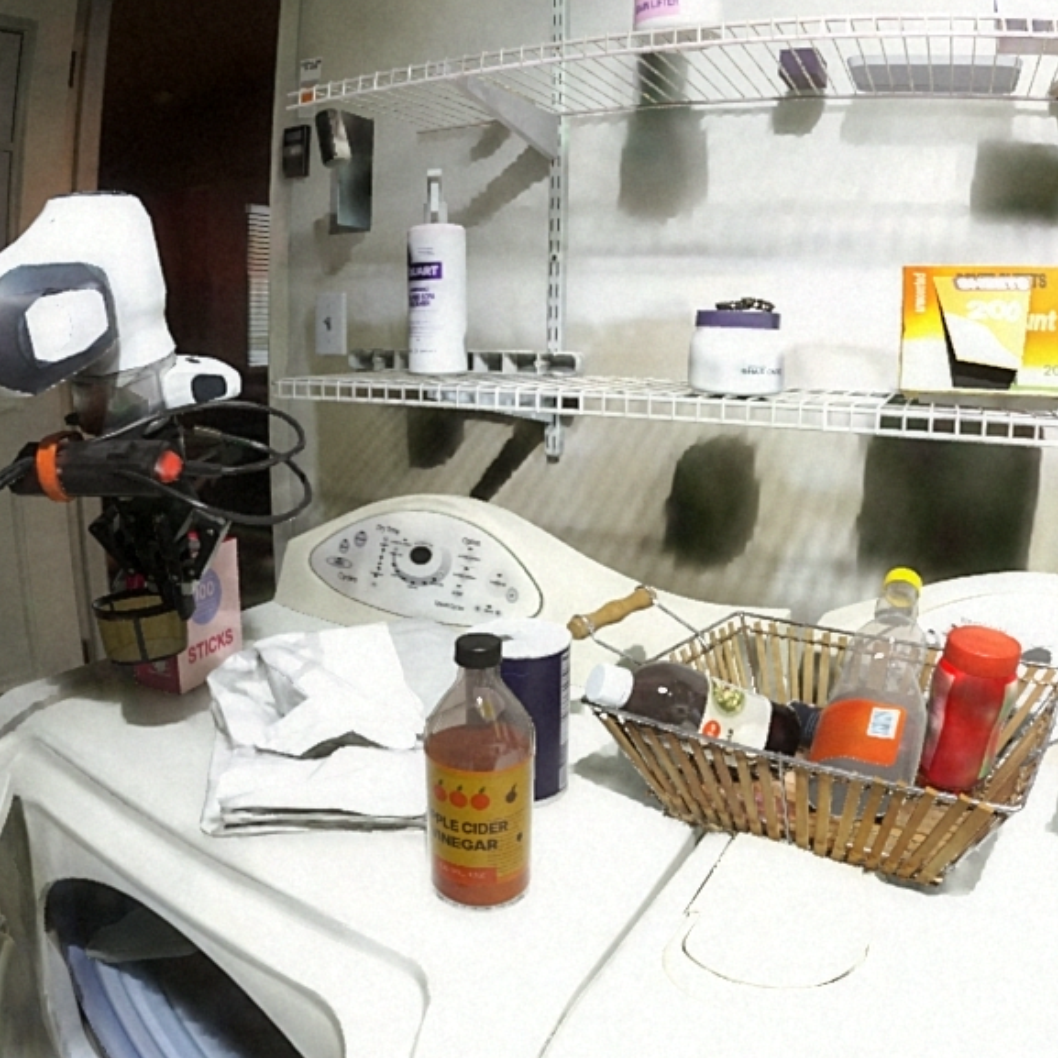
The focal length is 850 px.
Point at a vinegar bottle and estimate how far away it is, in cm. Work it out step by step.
Position in the image: (477, 871)
Edges: (425, 786), (533, 786)
Size in pixels = 533 - 425 = 108 px
Actual size ~ 6.8 cm
Depth = focal length * actual size / size in pixels = 850 * 6.8 / 108 = 53.5 cm
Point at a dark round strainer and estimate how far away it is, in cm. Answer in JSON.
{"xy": [131, 615], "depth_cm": 63.9}
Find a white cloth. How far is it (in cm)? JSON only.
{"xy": [334, 690], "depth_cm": 66.8}
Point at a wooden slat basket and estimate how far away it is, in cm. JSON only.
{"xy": [945, 824], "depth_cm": 43.5}
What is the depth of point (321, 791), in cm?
57.8
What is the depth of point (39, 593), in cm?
187.9
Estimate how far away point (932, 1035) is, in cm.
35.2
